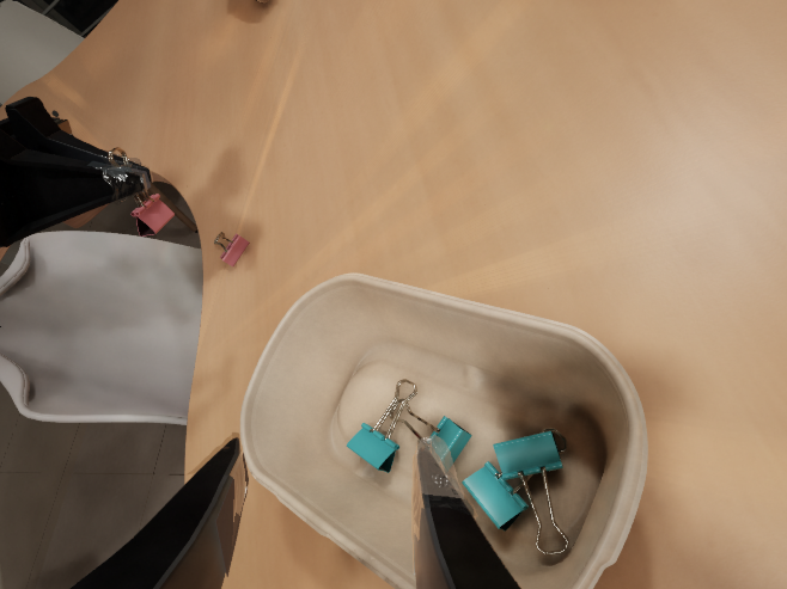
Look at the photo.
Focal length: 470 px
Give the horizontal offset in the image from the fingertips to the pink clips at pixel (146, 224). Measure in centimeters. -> 12.8 left
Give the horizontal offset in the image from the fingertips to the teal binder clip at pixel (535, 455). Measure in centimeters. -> 7.5 right
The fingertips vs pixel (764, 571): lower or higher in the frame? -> higher
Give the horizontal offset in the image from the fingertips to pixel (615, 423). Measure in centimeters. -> 9.6 right
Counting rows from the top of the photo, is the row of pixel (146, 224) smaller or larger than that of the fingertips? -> smaller
